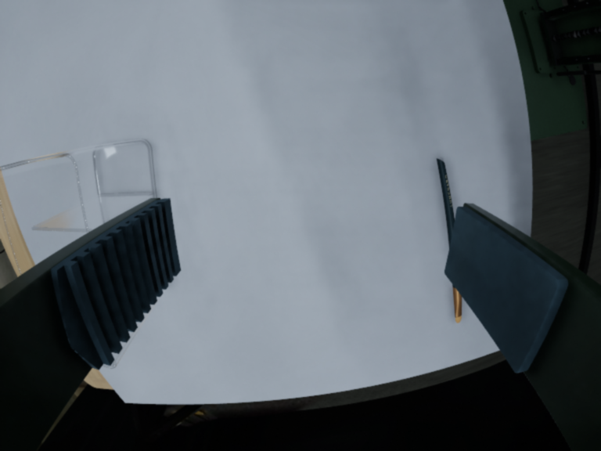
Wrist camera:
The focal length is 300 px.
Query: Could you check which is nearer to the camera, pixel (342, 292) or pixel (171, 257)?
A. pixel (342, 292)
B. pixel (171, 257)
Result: B. pixel (171, 257)
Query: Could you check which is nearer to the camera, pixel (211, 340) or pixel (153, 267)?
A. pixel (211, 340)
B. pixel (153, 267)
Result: B. pixel (153, 267)
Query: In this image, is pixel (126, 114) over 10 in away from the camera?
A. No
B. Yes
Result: A. No
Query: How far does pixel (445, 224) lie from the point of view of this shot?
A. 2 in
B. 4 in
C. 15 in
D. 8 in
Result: D. 8 in
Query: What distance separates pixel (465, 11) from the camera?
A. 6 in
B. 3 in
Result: A. 6 in
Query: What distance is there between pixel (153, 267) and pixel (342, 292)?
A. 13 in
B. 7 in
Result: B. 7 in
